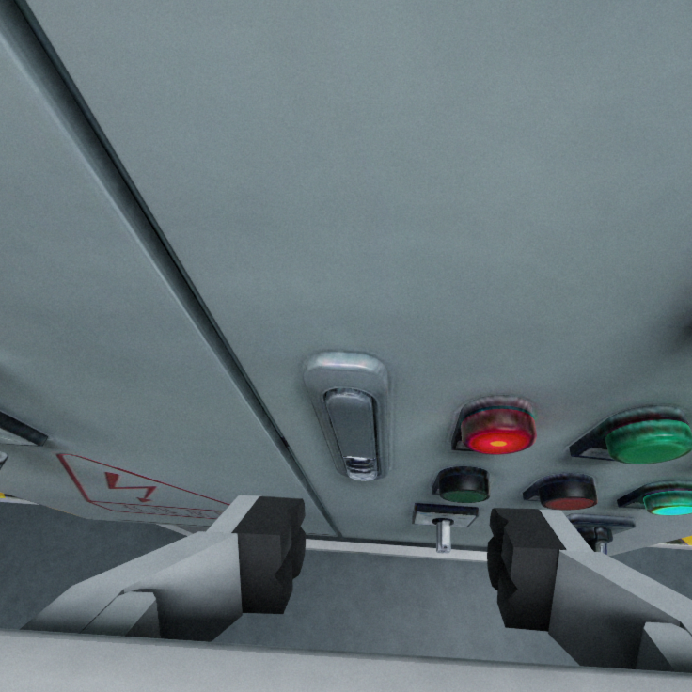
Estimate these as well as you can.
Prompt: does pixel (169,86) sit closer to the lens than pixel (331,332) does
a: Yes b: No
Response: a: Yes

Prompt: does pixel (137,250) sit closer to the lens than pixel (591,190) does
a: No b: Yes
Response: a: No

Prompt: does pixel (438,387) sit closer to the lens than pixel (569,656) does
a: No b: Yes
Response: b: Yes

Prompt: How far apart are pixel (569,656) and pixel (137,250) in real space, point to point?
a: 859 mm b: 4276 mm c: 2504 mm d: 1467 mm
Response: d: 1467 mm

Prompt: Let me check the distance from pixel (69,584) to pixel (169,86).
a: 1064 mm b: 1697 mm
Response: b: 1697 mm

